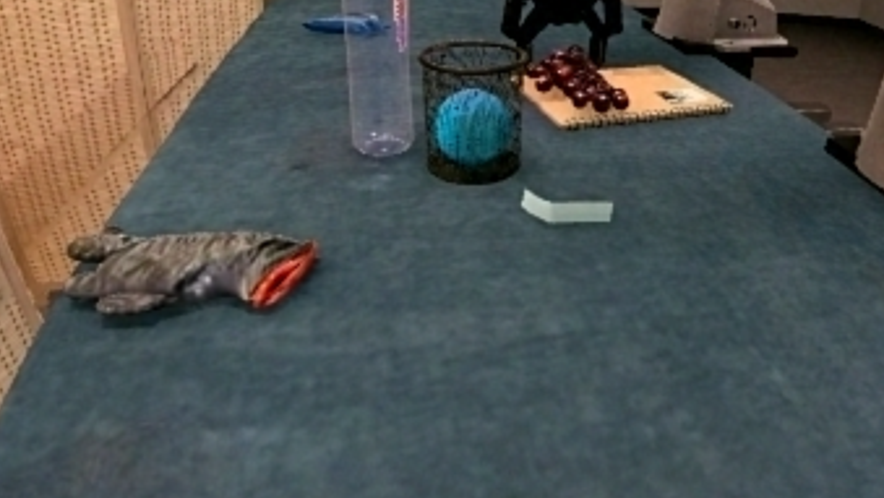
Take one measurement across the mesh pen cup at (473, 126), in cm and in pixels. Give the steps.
Actual size ~ 12.5 cm
Edge pixels: (473, 39), (473, 184)
Apparent size = 184 - 39 = 145 px
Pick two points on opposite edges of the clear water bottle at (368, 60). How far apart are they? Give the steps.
Actual size ~ 5.2 cm
Edge pixels: (346, 62), (409, 59)
Apparent size = sqrt((409 - 346)**2 + (62 - 59)**2) = 63 px
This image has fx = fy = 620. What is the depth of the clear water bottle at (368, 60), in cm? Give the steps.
Distance = focal length * actual size / apparent size = 620 * 5.2 / 63 = 51.2 cm
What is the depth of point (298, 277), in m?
0.365
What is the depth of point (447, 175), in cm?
49.6
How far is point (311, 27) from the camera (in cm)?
92.4
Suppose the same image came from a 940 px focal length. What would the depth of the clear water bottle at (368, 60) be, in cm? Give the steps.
Distance = focal length * actual size / apparent size = 940 * 5.2 / 63 = 77.6 cm
